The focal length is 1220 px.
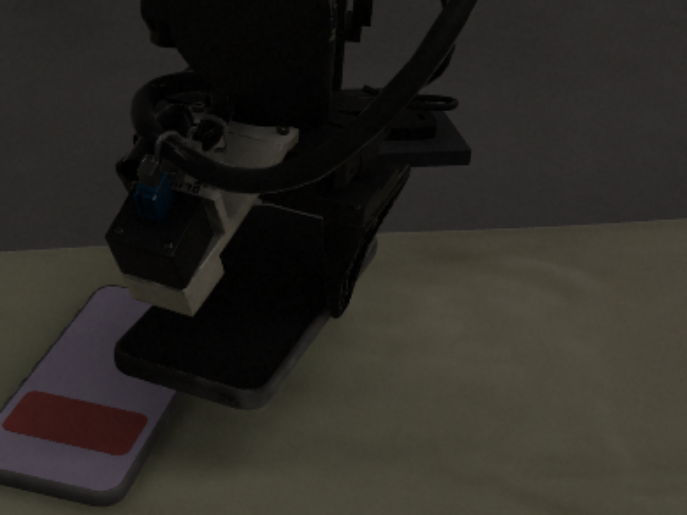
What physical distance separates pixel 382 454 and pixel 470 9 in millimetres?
279

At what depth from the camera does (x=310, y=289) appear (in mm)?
594

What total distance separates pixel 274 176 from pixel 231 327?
15.7 cm

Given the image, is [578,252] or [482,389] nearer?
[482,389]

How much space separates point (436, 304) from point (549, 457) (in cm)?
14.0

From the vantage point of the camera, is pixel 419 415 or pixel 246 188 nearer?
pixel 246 188

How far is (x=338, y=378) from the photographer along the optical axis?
25.54 inches

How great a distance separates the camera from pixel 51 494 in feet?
1.82

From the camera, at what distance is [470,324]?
705mm

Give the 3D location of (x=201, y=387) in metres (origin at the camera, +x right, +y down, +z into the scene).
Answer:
(-0.061, 0.056, 0.529)

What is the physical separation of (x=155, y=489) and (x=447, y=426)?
0.15 meters

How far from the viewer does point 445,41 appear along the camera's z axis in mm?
385

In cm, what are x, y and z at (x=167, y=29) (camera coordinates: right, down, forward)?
(-6.7, -8.7, 46.2)

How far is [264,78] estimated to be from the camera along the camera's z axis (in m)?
0.43

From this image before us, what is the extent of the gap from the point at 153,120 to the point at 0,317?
0.24 m

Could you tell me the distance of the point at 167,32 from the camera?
0.46m

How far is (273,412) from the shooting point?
62.0 cm

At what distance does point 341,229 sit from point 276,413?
0.14 meters

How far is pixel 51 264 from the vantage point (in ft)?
2.37

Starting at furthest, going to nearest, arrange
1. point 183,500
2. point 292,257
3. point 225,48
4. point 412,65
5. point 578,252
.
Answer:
point 578,252 → point 292,257 → point 183,500 → point 225,48 → point 412,65

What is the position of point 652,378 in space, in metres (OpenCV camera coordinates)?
(0.172, 0.067, 0.674)

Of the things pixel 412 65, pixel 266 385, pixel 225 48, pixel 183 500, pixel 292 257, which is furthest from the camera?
pixel 292 257
